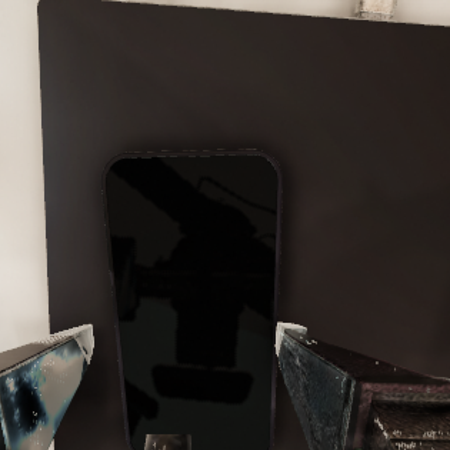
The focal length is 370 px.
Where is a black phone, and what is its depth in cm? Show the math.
Location: (212, 347)
Endpoints: (113, 305), (278, 305)
Size in the image = 278 - 113 = 165 px
Actual size ≈ 8.0 cm
Depth = focal length × actual size / size in the image = 370 × 8.0 / 165 = 17.9 cm
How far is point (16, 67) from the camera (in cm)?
17.7
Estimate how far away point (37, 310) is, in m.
0.212
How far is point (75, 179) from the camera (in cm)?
17.3
